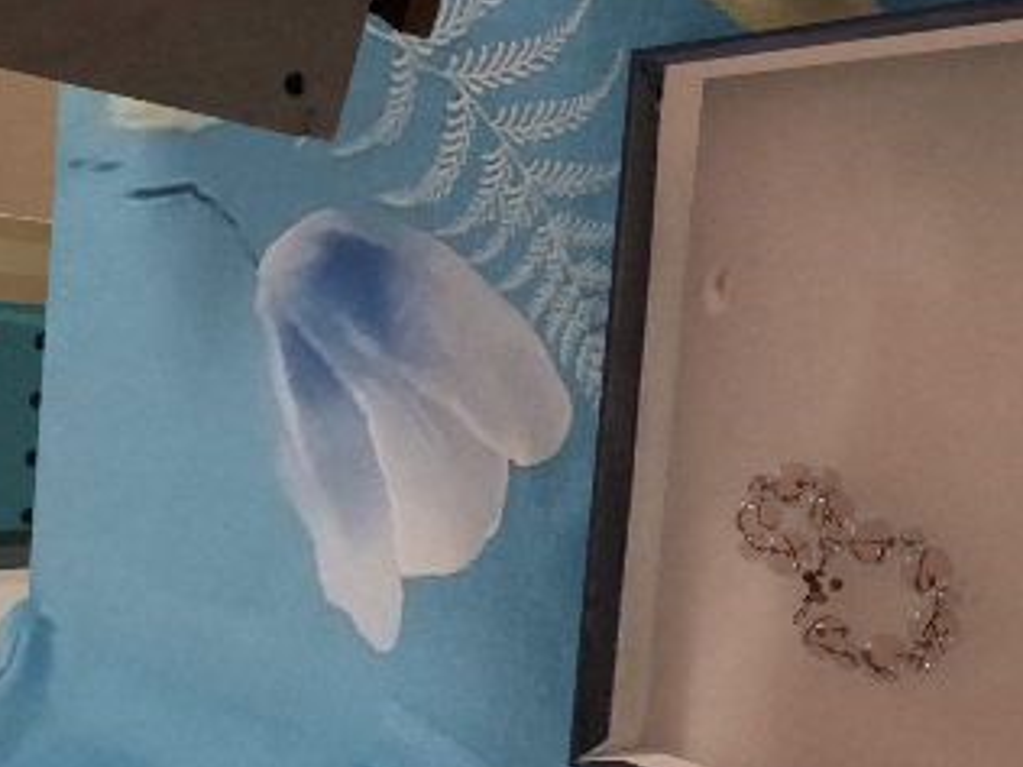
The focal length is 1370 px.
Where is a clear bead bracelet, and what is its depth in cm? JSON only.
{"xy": [940, 610], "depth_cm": 30.5}
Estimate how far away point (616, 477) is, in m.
0.362
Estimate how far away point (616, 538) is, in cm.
36.4
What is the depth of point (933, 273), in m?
0.323
